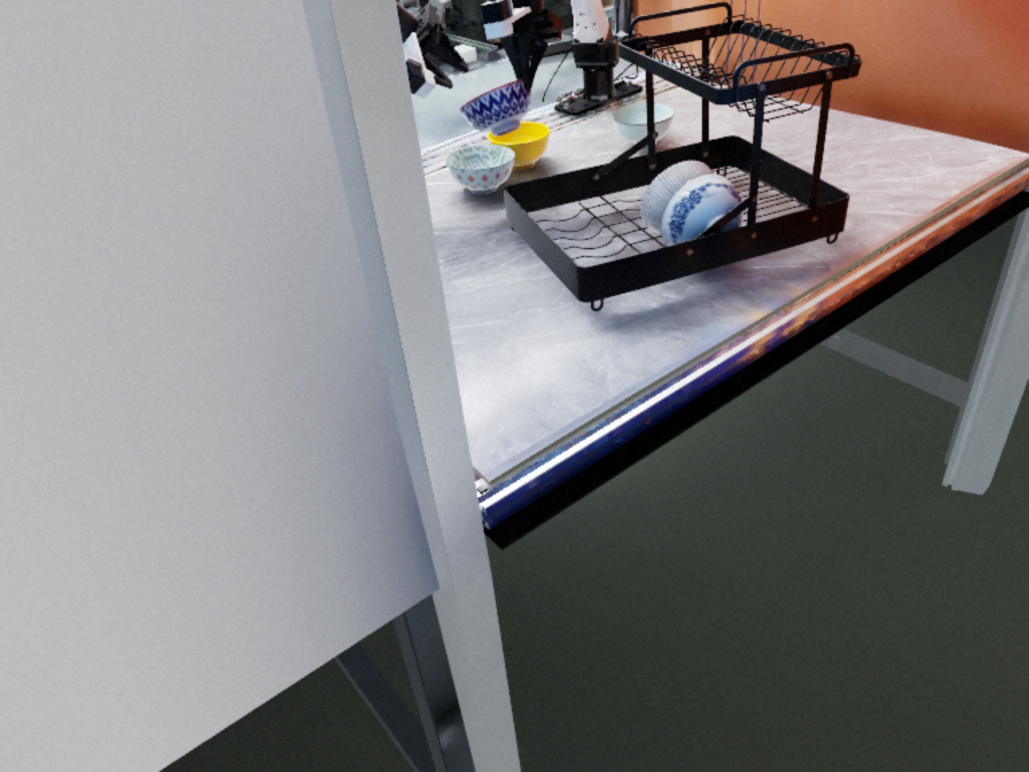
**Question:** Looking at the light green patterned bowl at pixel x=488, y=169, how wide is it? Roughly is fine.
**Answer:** 0.1 meters.

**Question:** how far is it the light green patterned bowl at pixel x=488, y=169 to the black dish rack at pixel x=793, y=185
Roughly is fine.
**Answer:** 0.5 meters.

